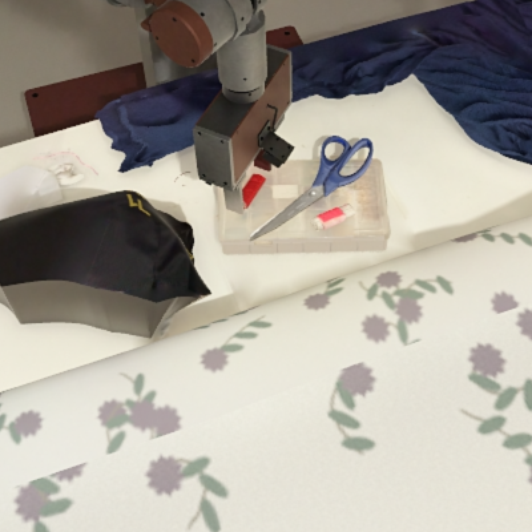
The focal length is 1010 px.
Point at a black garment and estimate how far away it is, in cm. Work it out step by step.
Position in the image: (105, 273)
Opposite edges: (58, 205), (85, 324)
Size in pixels = sqrt((85 - 58)**2 + (324 - 205)**2) = 122 px
Actual size ~ 14.1 cm
Distance = focal length * actual size / size in pixels = 1010 * 14.1 / 122 = 116.7 cm
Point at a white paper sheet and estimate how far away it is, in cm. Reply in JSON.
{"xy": [29, 188], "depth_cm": 129.2}
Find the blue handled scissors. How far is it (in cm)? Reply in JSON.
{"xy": [326, 174], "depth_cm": 122.9}
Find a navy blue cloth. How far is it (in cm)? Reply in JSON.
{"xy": [483, 79], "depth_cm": 134.0}
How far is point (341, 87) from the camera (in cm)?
137.1
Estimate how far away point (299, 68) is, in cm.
140.6
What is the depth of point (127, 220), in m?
1.129
